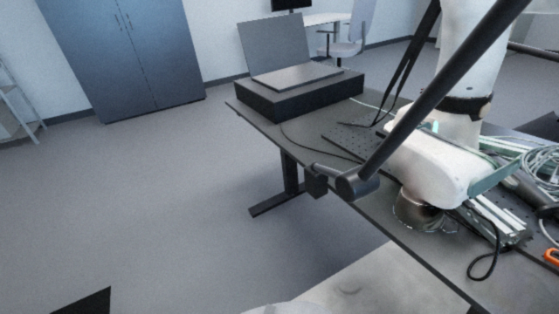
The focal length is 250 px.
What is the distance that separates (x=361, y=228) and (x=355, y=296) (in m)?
0.371

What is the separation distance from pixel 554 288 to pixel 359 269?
85.3cm

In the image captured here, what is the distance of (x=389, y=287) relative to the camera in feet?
3.580

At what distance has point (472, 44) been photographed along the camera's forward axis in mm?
170

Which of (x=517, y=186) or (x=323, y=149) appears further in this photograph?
(x=323, y=149)

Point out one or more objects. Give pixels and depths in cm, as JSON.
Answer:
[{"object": "laptop", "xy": [270, 51], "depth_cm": 113.1}, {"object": "black box", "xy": [248, 92], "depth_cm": 104.2}, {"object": "dark grey cylinder", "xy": [411, 205], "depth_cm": 47.8}]

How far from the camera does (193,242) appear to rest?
138.1cm

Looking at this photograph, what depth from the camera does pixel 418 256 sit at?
0.447 m

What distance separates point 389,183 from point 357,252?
0.764m

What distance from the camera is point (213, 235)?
1.413 meters

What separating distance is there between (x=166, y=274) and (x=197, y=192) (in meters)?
0.597

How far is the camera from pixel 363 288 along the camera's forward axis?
1098 mm

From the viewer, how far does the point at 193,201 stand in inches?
65.47

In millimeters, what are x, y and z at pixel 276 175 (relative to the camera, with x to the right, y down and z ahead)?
(-22, 135, 1808)

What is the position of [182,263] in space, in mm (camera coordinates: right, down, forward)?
(-495, 544, 1279)

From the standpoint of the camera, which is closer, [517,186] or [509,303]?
[509,303]

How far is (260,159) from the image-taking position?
6.567 feet

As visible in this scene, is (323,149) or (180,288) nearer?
(323,149)
